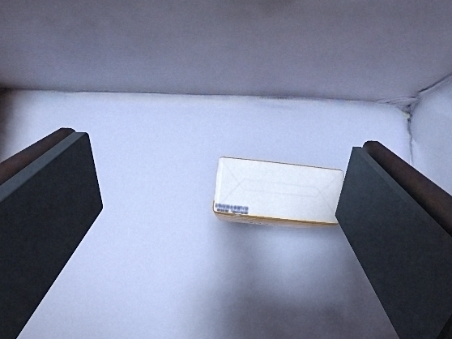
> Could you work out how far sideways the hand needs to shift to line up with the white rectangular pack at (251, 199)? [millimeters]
Right: 11 millimeters
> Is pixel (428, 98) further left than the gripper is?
No
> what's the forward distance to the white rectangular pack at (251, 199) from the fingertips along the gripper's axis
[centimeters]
3.2 centimeters
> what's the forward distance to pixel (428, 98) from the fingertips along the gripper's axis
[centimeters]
12.1 centimeters
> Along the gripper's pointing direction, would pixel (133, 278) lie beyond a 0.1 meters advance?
No
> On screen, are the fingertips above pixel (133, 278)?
Yes
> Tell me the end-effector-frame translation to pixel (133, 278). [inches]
Left: 2.2 inches; down: 4.0 inches; forward: 2.5 inches
